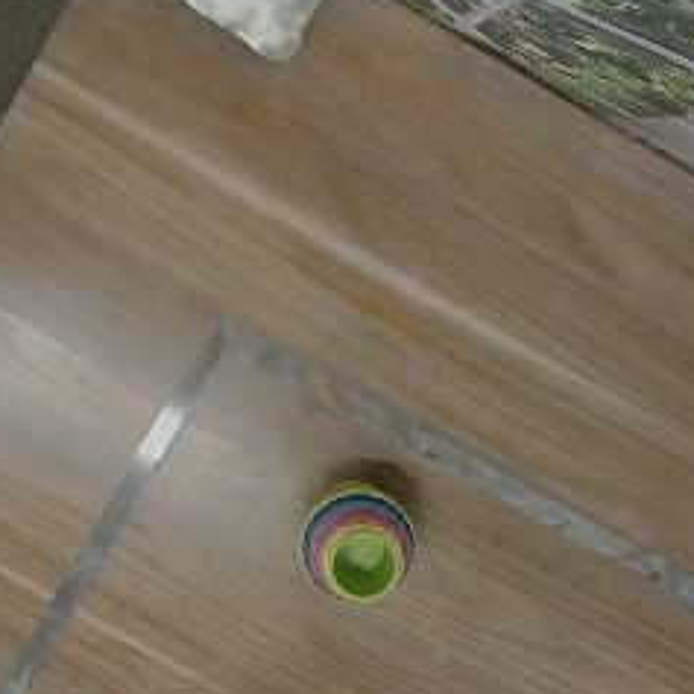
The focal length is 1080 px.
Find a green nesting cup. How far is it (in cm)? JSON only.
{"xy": [361, 560], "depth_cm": 77.3}
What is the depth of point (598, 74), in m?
0.640
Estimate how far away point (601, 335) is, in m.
0.804
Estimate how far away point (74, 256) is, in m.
0.798
